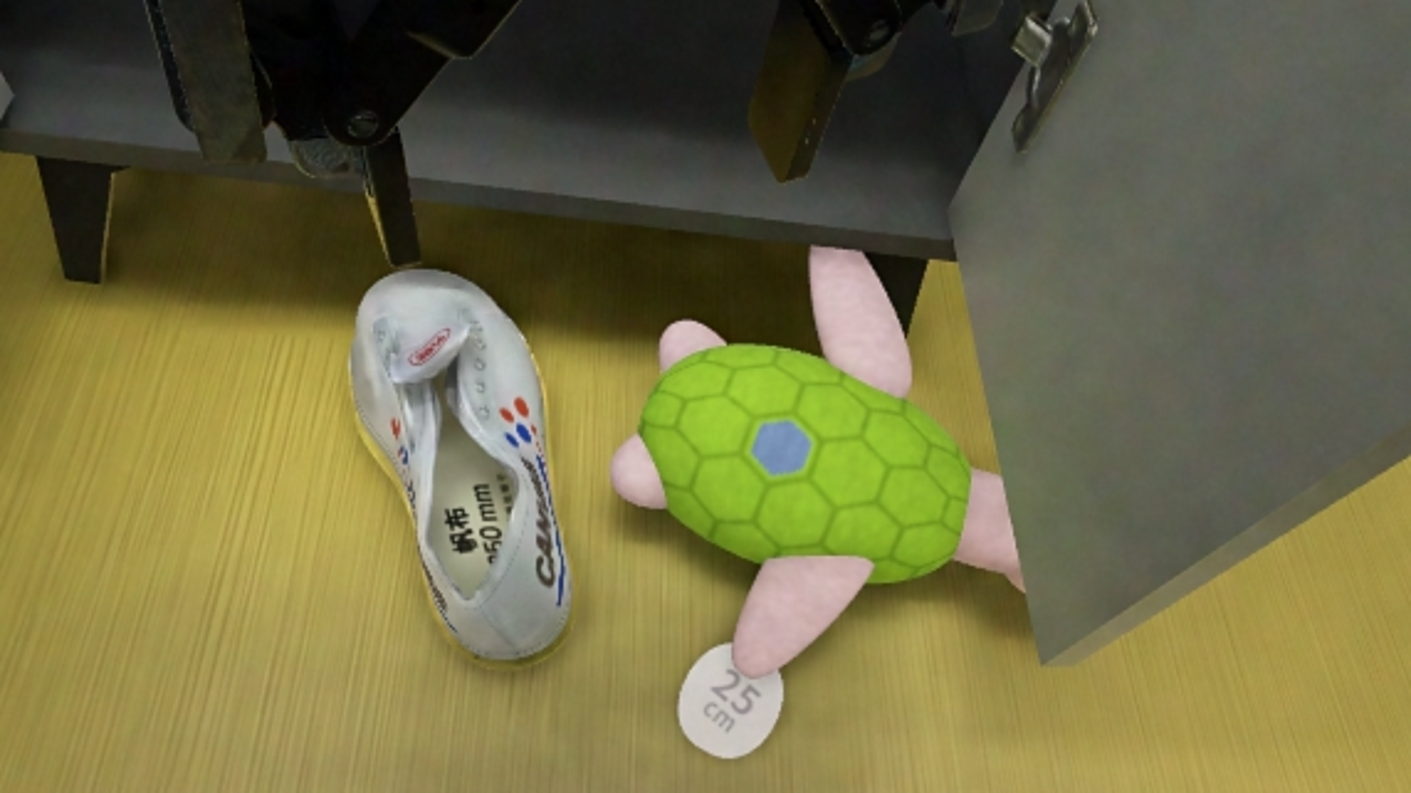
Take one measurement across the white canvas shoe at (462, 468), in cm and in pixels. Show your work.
Real span ≈ 8.7 cm
Edges: (400, 494), (550, 434)
Span in the image = sqrt((550 - 400)^2 + (494 - 434)^2) = 162 px
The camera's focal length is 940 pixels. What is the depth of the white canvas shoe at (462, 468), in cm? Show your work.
Depth = focal length * real span / span in the image = 940 * 8.7 / 162 = 50.5 cm
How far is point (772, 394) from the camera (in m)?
0.447
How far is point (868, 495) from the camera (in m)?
0.440
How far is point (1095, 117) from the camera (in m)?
0.354
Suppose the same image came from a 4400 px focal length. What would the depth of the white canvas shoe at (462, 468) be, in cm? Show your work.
Depth = focal length * real span / span in the image = 4400 * 8.7 / 162 = 236.3 cm
